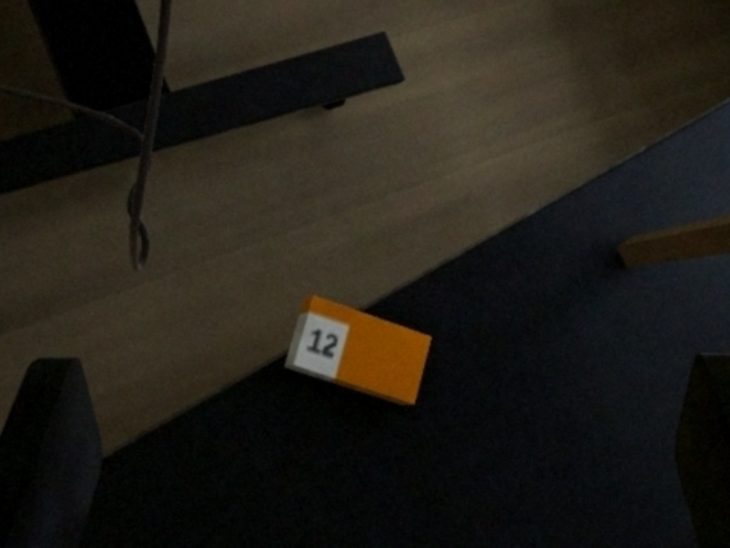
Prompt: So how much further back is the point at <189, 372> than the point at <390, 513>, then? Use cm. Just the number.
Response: 37.0

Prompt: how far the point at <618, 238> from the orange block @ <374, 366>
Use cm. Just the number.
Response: 25.5

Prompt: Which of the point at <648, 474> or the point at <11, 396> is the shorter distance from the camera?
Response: point at <648, 474>

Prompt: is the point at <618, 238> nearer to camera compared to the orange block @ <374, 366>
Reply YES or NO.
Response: NO

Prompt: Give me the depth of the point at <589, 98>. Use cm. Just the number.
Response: 136.8

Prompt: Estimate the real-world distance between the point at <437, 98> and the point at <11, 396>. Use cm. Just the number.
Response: 60.8

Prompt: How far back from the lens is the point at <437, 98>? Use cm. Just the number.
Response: 128.4

